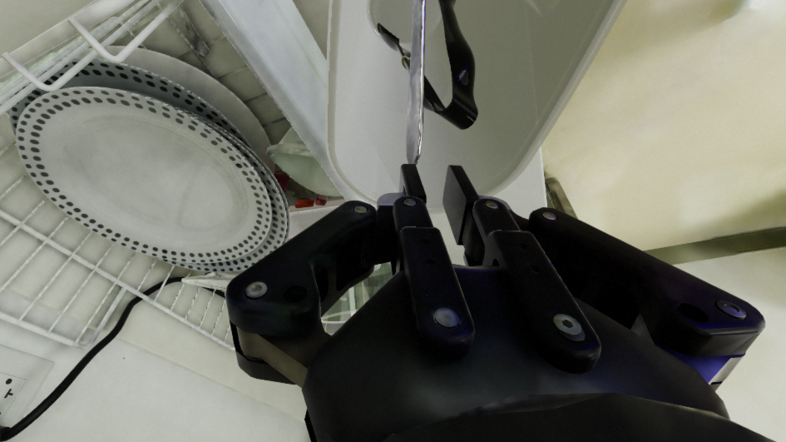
(1) Find: distance between gripper tips and the black utensil near (457, 112).
Solution: 54 mm
(2) fingertips to the table knife, full move in tool frame pls
Solution: Left: 1 mm, up: 64 mm, forward: 84 mm
(3) Compute the displacement from the fingertips to the surface at (177, 188) in the end-effector frame.
Solution: Left: 257 mm, down: 112 mm, forward: 195 mm
(4) I'm aiming for the surface at (82, 72): left or right from here?
Solution: Left
(5) Work out how far the surface at (82, 72) is from the camera's viewpoint.
Solution: 314 mm
